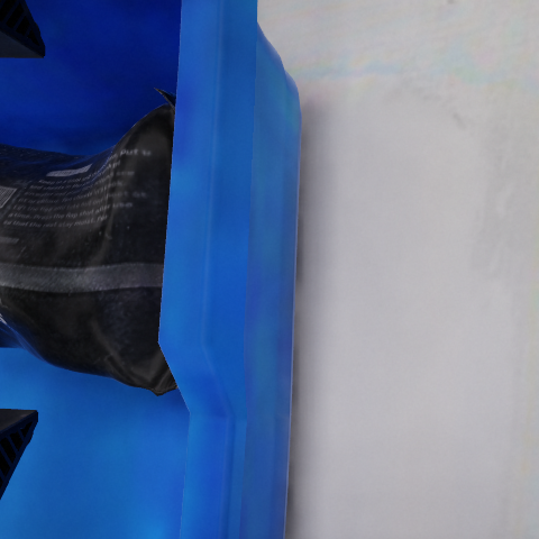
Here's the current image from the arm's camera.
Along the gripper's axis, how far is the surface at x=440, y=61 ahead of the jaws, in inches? 0.3
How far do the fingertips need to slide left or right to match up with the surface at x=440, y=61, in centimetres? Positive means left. -11.9
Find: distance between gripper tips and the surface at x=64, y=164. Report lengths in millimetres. 42
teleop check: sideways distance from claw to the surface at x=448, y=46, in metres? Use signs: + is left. -0.121
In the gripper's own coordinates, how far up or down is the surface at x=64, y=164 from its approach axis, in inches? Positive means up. 1.0
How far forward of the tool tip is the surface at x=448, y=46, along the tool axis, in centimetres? 0.7
